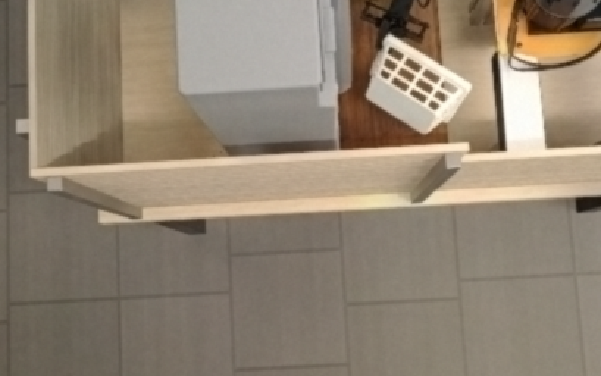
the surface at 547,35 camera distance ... 4 feet
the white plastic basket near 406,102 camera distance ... 4 feet
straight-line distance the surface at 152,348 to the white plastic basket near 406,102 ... 4 feet
